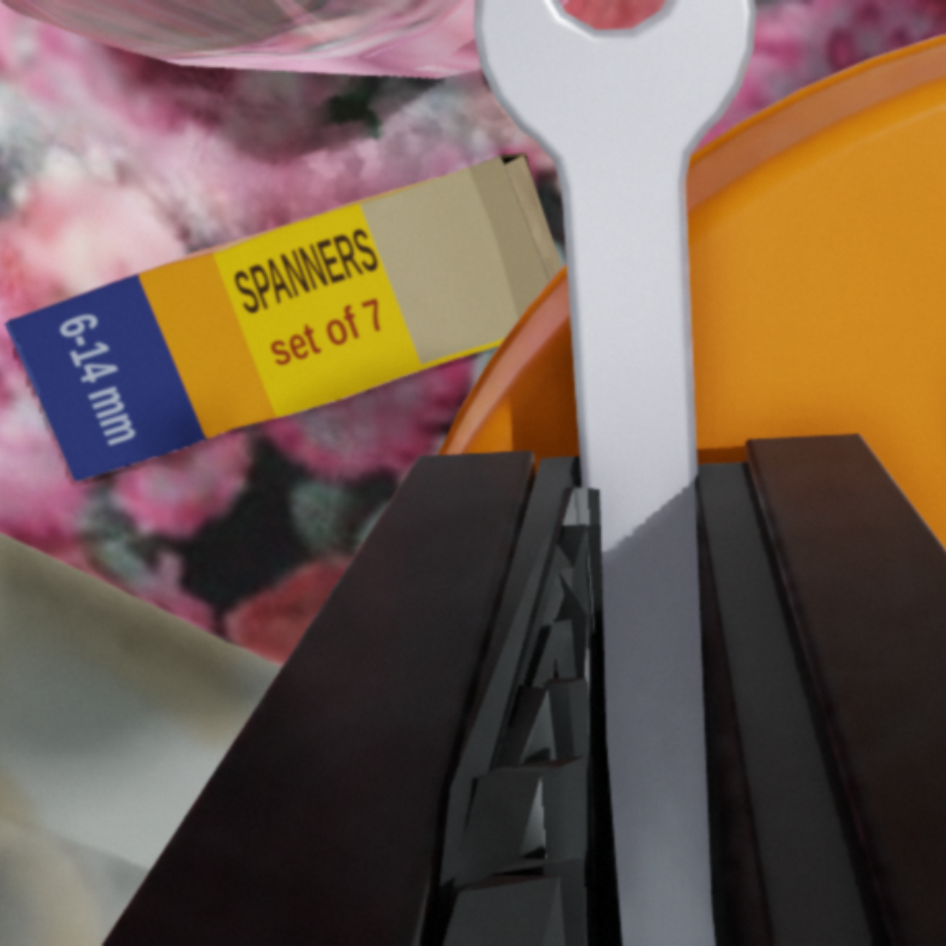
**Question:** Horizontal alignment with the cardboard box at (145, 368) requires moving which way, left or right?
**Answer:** left

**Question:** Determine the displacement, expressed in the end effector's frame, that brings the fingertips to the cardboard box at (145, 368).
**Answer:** left 101 mm, down 26 mm and forward 210 mm

